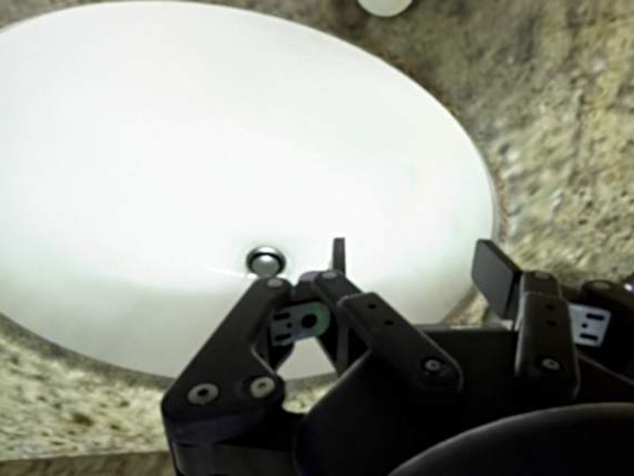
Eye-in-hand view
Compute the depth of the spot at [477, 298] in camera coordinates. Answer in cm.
30.6
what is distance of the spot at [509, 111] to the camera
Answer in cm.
20.2
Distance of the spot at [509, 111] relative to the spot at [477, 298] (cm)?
16.9
